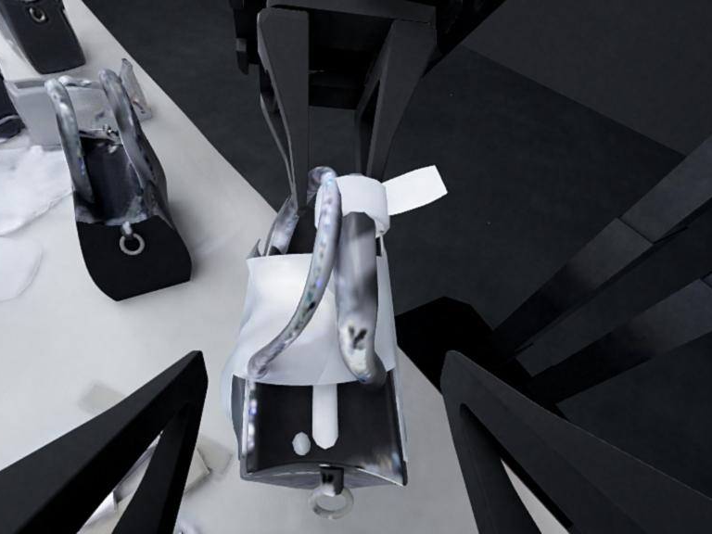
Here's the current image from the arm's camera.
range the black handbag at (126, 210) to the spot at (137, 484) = 28cm
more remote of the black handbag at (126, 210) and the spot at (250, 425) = The black handbag at (126, 210)
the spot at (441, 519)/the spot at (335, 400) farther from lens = The spot at (441, 519)
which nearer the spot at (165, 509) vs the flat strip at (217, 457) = The spot at (165, 509)
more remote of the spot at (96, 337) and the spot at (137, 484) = The spot at (96, 337)
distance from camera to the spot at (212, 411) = 37cm
